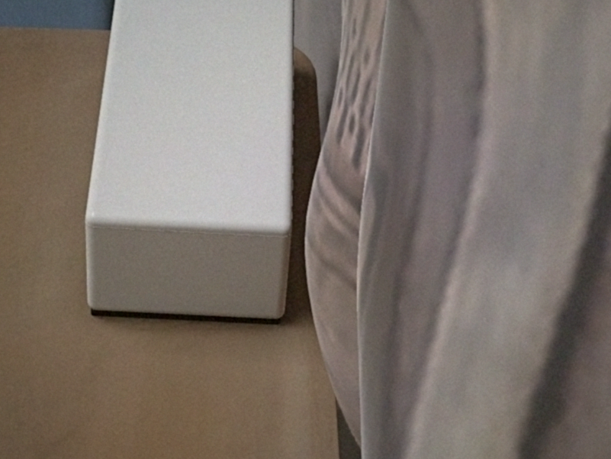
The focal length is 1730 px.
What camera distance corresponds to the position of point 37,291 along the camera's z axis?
573 millimetres

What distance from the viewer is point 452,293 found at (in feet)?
0.804

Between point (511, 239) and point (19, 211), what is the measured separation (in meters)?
0.386

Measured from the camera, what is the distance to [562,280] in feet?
0.739

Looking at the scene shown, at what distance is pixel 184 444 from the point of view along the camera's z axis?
53.1 centimetres

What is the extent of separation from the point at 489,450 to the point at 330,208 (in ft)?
0.658

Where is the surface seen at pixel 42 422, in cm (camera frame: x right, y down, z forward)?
(-8.1, 5.9, 53.3)

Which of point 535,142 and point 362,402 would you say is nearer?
point 535,142

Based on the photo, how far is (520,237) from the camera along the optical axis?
0.767ft

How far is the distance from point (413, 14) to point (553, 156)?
4.6 centimetres

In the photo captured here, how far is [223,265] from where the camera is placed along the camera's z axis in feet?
1.799

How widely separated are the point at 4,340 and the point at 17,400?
0.026 m

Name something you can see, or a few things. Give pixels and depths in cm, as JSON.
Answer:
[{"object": "white box", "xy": [157, 195], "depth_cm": 54.4}]

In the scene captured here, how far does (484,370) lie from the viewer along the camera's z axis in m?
0.236

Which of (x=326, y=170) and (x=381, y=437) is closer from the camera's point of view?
(x=381, y=437)

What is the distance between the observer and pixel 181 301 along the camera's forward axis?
0.560 metres

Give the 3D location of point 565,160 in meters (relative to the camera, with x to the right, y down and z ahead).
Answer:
(0.034, -0.009, 0.228)

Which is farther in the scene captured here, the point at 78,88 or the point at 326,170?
the point at 78,88
